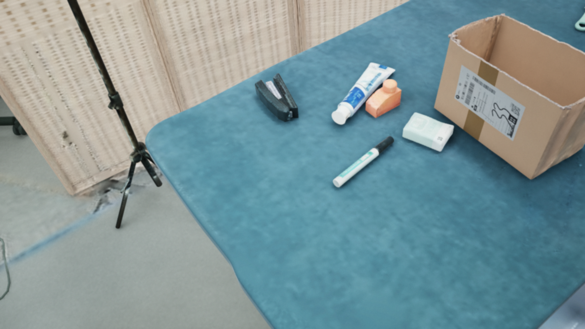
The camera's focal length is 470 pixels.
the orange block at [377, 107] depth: 0.884m
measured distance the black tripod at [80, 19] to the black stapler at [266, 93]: 0.593m
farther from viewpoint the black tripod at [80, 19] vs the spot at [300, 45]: The spot at [300, 45]
